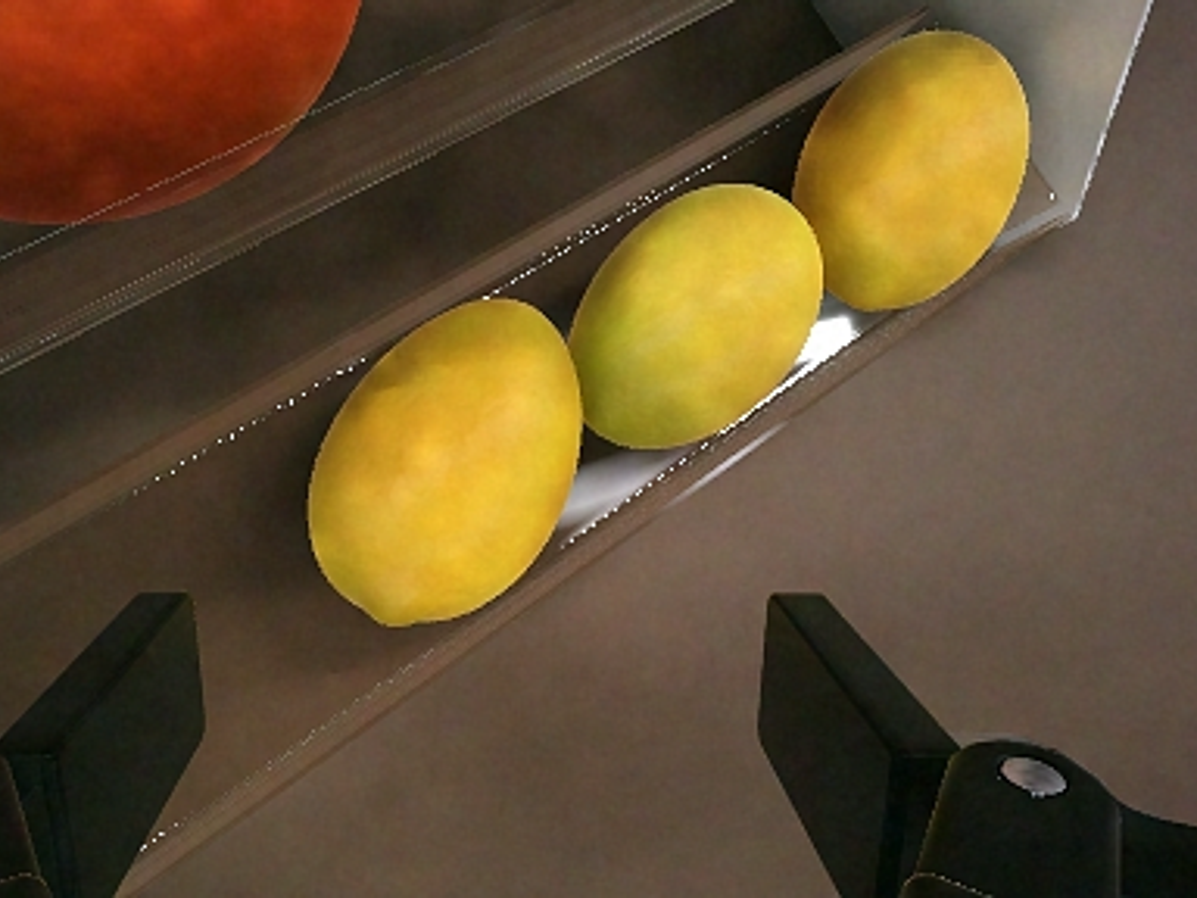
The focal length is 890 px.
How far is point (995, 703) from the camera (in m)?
0.26
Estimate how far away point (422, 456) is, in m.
0.17
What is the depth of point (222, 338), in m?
0.23
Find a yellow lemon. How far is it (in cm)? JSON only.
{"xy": [453, 512], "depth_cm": 17.4}
